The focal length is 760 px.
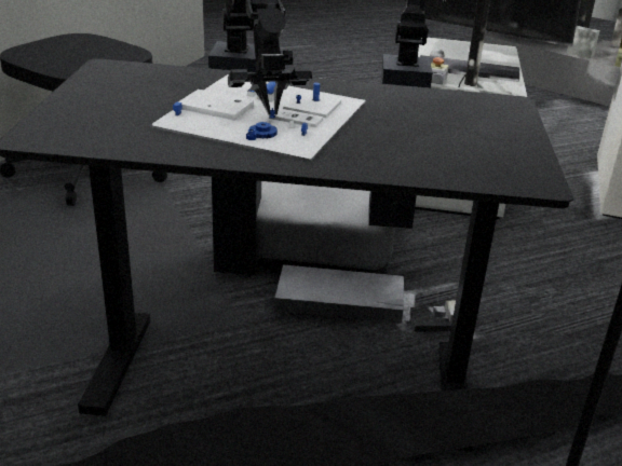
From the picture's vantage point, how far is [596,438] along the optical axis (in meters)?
1.96

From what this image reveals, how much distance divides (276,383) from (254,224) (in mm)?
569

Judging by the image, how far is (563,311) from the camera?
244.6 centimetres

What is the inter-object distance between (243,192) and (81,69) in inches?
24.35

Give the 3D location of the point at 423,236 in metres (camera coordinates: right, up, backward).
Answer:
(0.421, -0.014, -2.814)

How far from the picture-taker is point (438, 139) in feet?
5.70

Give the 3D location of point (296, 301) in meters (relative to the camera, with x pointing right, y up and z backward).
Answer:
(-0.045, -0.212, -2.350)

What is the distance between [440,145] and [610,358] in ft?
2.04

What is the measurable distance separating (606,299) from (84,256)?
1.77 m

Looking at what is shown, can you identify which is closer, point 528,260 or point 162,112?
point 162,112

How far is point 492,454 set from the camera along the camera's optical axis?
1904 mm

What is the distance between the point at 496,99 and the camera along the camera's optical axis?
6.503 ft

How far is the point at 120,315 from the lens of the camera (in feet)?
6.83

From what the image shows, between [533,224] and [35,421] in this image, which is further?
[533,224]

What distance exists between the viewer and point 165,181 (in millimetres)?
3096

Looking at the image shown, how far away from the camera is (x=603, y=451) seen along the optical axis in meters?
1.93

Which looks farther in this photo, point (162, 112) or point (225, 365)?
point (225, 365)

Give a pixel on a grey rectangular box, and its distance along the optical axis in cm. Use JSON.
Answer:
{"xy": [381, 293], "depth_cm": 239.2}
